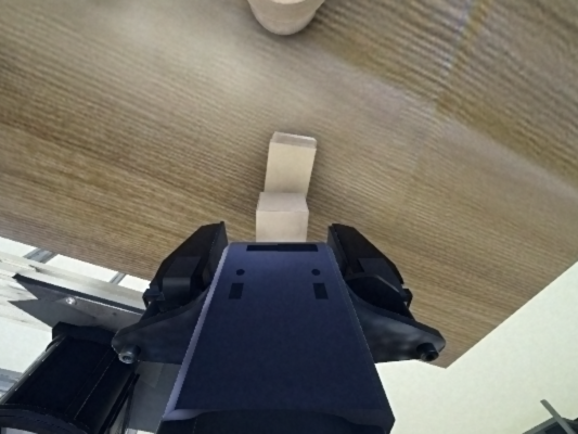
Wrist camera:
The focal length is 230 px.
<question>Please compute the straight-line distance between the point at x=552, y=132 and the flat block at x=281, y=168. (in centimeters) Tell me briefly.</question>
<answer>It's about 20.0 centimeters.</answer>
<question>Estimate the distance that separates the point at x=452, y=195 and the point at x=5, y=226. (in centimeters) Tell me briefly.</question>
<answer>Roughly 38.1 centimeters.</answer>
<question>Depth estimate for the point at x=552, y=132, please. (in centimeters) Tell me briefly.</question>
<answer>Roughly 17.8 centimeters.</answer>
